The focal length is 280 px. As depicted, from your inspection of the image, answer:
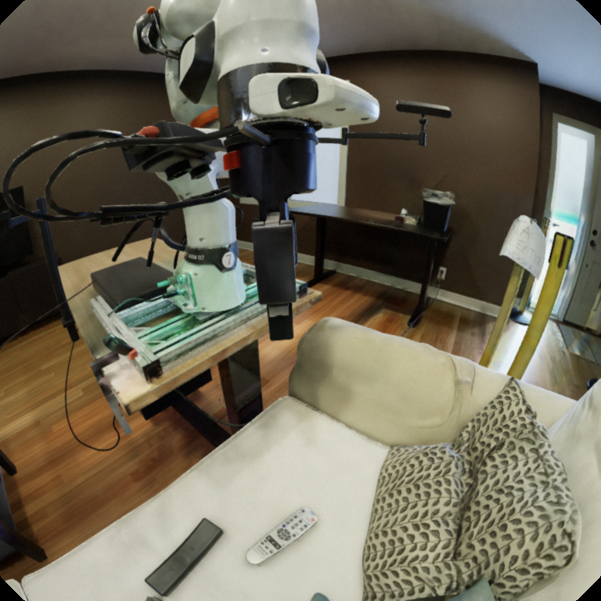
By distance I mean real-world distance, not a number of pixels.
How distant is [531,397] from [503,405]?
147mm

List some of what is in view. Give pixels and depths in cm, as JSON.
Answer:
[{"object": "leaf patterned pillow", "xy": [449, 518], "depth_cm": 32.5}, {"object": "silver remote control", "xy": [293, 531], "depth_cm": 40.8}, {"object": "post", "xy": [563, 243], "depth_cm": 56.4}, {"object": "black handset", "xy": [206, 534], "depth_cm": 37.4}]

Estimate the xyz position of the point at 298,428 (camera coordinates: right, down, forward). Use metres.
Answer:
(-0.005, 0.326, 0.666)

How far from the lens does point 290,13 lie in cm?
13.1

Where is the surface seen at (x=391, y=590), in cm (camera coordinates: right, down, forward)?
(14.7, 46.6, 26.0)

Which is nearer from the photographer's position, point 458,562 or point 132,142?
point 132,142

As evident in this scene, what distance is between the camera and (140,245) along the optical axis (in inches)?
51.52

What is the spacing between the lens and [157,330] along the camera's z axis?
21.51 inches

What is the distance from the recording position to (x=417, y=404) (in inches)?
23.66

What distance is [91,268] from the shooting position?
3.298 feet

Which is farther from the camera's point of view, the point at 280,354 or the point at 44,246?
the point at 280,354

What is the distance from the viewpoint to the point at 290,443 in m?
0.62

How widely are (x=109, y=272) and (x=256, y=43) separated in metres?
0.89

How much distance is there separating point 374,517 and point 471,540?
21.1 centimetres

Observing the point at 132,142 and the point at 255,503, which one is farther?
the point at 255,503

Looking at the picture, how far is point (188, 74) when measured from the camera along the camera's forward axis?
18.9 cm

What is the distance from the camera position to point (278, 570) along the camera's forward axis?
0.34 meters

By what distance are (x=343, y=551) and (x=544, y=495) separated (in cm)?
37.1
